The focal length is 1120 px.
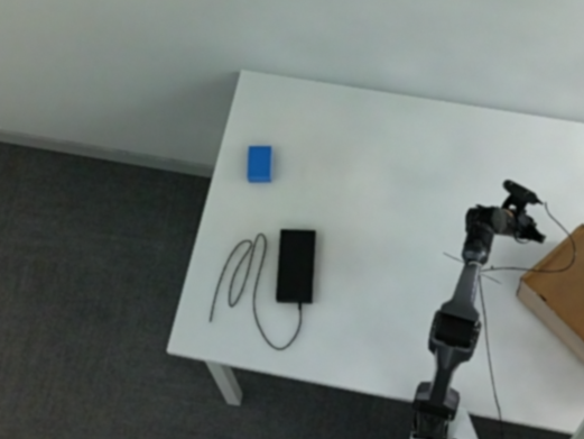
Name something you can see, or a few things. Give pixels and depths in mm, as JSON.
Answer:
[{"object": "blue box", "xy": [255, 154], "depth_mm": 2890}, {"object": "laptop charger", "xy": [293, 285], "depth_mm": 2749}]

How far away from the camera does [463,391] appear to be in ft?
8.687

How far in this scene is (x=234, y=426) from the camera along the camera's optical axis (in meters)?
3.417

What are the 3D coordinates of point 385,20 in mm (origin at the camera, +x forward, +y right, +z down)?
(2660, 222, -473)

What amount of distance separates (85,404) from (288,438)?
2.099 feet

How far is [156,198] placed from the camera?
3733mm

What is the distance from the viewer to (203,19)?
111.79 inches

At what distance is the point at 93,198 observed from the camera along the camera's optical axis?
3751 millimetres

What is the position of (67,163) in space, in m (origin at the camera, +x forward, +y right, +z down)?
(3.809, -0.763, -0.191)

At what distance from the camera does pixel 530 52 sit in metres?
2.647

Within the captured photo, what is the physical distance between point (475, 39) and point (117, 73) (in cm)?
110.1

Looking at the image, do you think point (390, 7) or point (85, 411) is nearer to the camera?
point (390, 7)

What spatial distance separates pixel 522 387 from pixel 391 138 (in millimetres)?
722

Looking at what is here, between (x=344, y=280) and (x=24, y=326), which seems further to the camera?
(x=24, y=326)

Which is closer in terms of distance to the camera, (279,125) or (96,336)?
(279,125)

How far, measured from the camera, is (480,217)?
7.727ft

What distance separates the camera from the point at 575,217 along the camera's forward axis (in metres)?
2.795

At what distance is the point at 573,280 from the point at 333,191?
643 mm
